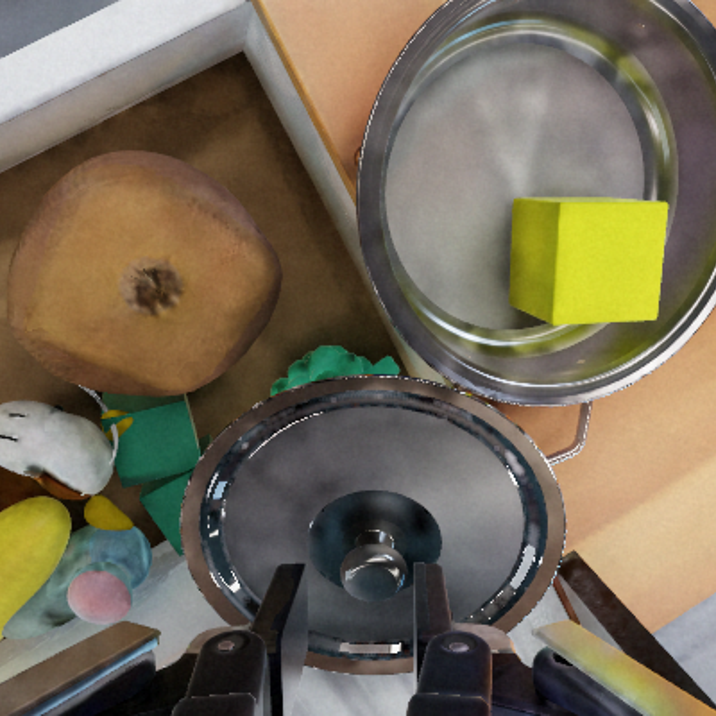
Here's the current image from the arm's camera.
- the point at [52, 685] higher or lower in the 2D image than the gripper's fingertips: lower
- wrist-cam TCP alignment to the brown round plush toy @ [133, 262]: 67 millimetres to the left, 83 millimetres up
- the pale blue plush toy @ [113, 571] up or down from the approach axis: down
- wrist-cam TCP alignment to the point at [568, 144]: 54 millimetres to the right, 114 millimetres up
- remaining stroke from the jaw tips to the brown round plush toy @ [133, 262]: 36 millimetres
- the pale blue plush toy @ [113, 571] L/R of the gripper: left
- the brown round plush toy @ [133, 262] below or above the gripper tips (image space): above
